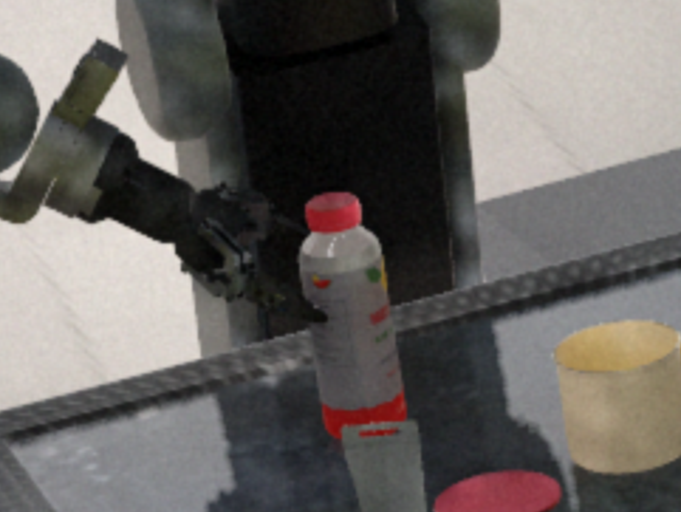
### What's the range from the camera to the cream mug at column 611, row 411?
The camera is 437 centimetres from the cream mug at column 611, row 411.

### How far away from the viewer does the plastic drink bottle at column 346, row 261 sit?
The plastic drink bottle at column 346, row 261 sits about 446 centimetres away.

### Depth reading at the point at column 363, row 83?
I'd estimate 469 centimetres.

### Does the red round coaster at column 470, row 510 lie beyond 200 centimetres of the camera?
Yes

### In this picture, how far from the camera is the point at column 281, row 145?
Depth: 470 centimetres.

### Distance of the point at column 402, row 154 from the lens?
The depth is 474 centimetres.

